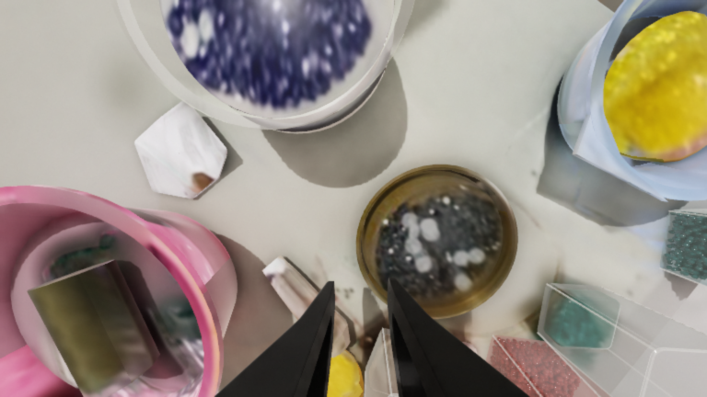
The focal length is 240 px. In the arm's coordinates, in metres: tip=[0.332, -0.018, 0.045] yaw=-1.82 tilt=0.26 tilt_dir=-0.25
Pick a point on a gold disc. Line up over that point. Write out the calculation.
Gold disc: at (423, 242)
Spot straight below the gripper: (359, 252)
Gap right in the picture ≈ 0.043 m
Gap up in the picture ≈ 0.005 m
Picture right, in the arm's axes = (cos(yaw), sin(yaw)) = (cos(-1.82), sin(-1.82)) = (-0.247, -0.969)
Picture up, in the arm's axes = (-sin(yaw), cos(yaw)) = (0.969, -0.247)
Move = gap right × picture right + gap up × picture up = 0.043 × (-0.247, -0.969) + 0.005 × (0.969, -0.247) = (-0.006, -0.043) m
Goal = tip + move = (0.332, -0.018) + (-0.006, -0.043) = (0.326, -0.061) m
Distance to move = √((-0.006)² + (-0.043)²) = 0.043 m
Lined up already (within 0.02 m)? 0.043 ≥ 0.02, so no
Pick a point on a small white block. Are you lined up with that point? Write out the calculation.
Small white block: at (169, 163)
Spot straight below the gripper: (359, 252)
Gap right in the picture ≈ -0.128 m
Gap up in the picture ≈ 0.060 m
Picture right, in the arm's axes = (cos(yaw), sin(yaw)) = (cos(-1.82), sin(-1.82)) = (-0.247, -0.969)
Picture up, in the arm's axes = (-sin(yaw), cos(yaw)) = (0.969, -0.247)
Move = gap right × picture right + gap up × picture up = -0.128 × (-0.247, -0.969) + 0.060 × (0.969, -0.247) = (0.090, 0.109) m
Goal = tip + move = (0.332, -0.018) + (0.090, 0.109) = (0.422, 0.091) m
Distance to move = √(0.090² + 0.109²) = 0.141 m
Lined up (within 0.02 m)? 0.141 ≥ 0.02, so no
